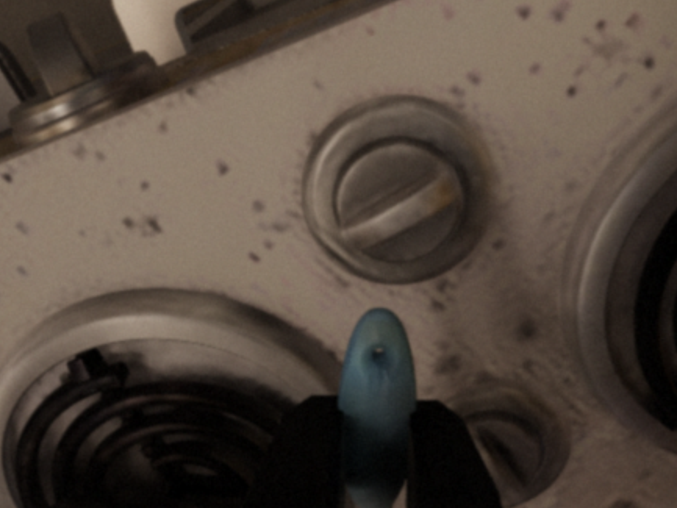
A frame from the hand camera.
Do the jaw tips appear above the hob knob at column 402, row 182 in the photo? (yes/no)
No.

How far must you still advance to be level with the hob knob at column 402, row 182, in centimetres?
5.6 cm in the pointing direction.

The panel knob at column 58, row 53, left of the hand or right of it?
The answer is left.

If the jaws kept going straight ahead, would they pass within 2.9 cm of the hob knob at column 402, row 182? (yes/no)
No

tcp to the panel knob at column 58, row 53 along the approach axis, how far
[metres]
About 0.103 m along the axis.

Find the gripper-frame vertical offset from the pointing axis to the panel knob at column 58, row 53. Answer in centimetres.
Move the gripper 6.5 cm up.

